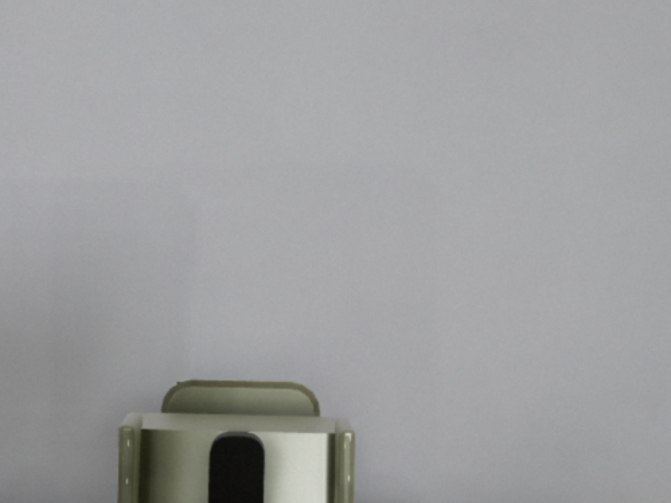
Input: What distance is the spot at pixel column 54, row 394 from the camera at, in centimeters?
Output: 17.3 cm from the camera.
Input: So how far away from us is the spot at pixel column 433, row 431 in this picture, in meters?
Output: 0.174 m or so.
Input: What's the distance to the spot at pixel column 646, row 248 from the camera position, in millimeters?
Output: 174 mm or so.
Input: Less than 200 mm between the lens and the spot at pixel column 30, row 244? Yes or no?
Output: Yes.
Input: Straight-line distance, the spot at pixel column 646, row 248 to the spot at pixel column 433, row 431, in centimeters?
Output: About 3.1 cm.
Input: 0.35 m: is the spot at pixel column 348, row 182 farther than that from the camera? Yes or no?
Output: No.
